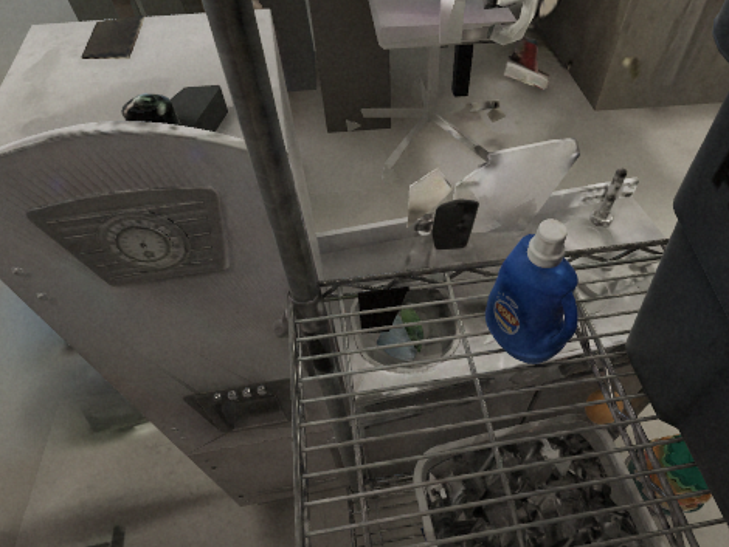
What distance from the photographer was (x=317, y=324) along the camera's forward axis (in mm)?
453

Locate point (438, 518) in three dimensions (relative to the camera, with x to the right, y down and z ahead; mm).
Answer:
(123, 406, 735)

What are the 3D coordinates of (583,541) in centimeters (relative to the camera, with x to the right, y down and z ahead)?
(34.9, 42.7, 68.0)

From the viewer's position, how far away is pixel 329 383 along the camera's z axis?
547 mm

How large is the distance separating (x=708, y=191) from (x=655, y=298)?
0.097m

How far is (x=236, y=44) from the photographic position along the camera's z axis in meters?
0.272

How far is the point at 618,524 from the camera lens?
2.268ft

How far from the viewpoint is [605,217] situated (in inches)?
32.32

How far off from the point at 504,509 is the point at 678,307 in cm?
57.2

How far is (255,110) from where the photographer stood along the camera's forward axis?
0.300 meters

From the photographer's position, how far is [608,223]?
0.818m

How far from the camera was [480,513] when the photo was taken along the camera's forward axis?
2.370ft

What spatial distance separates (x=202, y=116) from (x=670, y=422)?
433 mm

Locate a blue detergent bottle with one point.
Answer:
[528,304]
